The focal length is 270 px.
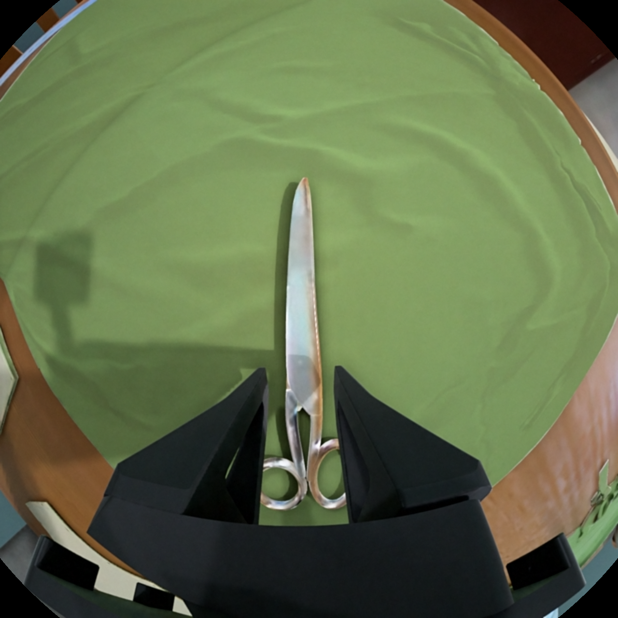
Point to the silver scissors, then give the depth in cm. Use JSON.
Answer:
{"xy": [297, 334], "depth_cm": 12.3}

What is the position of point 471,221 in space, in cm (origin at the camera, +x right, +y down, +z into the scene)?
(9.1, -4.9, 12.8)

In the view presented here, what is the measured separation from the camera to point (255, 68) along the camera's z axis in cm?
12.0

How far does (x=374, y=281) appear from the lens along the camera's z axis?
12.9 cm

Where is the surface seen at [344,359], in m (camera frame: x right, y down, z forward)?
(0.017, 0.025, 0.131)

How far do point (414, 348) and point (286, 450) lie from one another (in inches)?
3.43

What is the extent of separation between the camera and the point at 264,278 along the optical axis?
128 millimetres

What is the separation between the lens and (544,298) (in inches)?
5.21

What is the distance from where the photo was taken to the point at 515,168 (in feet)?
0.415

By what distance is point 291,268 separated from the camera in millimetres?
121

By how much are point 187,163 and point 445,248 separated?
145mm

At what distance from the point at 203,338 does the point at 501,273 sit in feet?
0.552

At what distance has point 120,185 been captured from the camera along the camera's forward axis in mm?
123

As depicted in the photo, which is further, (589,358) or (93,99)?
(589,358)

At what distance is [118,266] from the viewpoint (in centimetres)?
12.6

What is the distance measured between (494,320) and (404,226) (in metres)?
0.076
